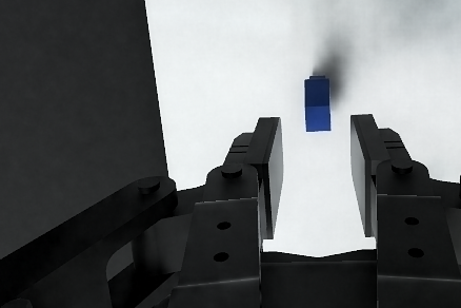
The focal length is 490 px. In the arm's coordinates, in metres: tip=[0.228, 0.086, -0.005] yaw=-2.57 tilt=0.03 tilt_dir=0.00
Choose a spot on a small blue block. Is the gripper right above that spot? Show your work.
Small blue block: at (318, 115)
Where the gripper would land: (317, 127)
Error right in the picture ≈ 0.000 m
Error up in the picture ≈ 0.004 m
Picture right, in the arm's axes = (cos(yaw), sin(yaw)) = (cos(-2.57), sin(-2.57)) = (-0.841, -0.541)
Picture up, in the arm's axes = (-sin(yaw), cos(yaw)) = (0.541, -0.841)
Move = error right · picture right + error up · picture up = 0.000 · (-0.841, -0.541) + 0.004 · (0.541, -0.841) = (0.002, -0.003) m
Goal = tip + move = (0.228, 0.086) + (0.002, -0.003) = (0.230, 0.083) m
Length of the move = √(0.002² + (-0.003)²) = 0.004 m
Lined up (within 0.02 m)? 0.004 < 0.02, so yes
